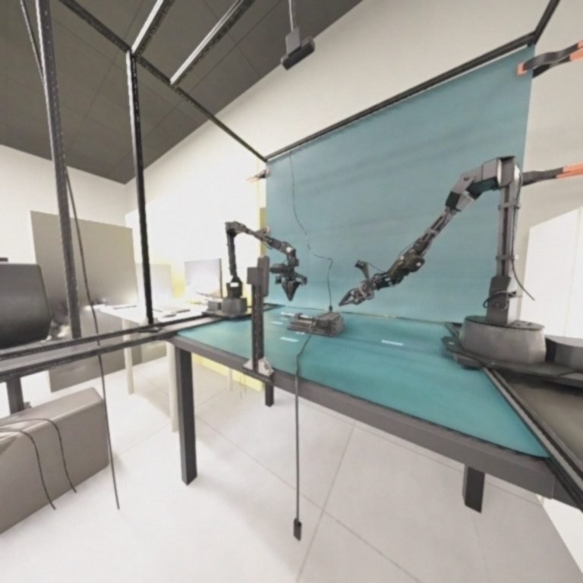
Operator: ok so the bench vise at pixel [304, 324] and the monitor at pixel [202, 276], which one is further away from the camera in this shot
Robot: the monitor
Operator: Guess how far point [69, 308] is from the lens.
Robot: roughly 21.8 in
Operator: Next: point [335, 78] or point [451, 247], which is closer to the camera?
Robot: point [451, 247]
